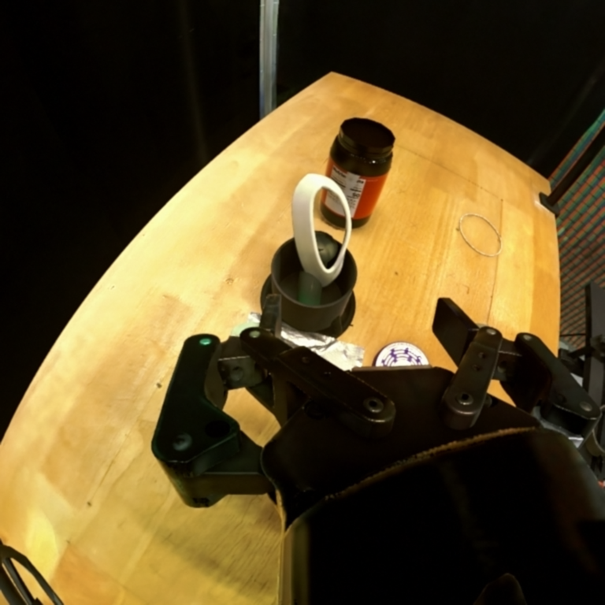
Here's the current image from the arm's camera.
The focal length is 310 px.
For this image, is the camera closer to the spot at pixel (362, 98) or not, when compared with the spot at pixel (348, 484)?

No.

nearer the camera? the spot at pixel (521, 33) or the spot at pixel (291, 68)

The spot at pixel (521, 33).

Depth reading at the spot at pixel (208, 191)? [centimeters]

39.4 centimeters.

Measure the straight-line distance from the spot at pixel (61, 291) to the spot at pixel (22, 166). [centimeters]

28.7 centimeters.

distance from the spot at pixel (362, 98) to the spot at pixel (348, 484)? [centimeters]

69.9 centimeters.

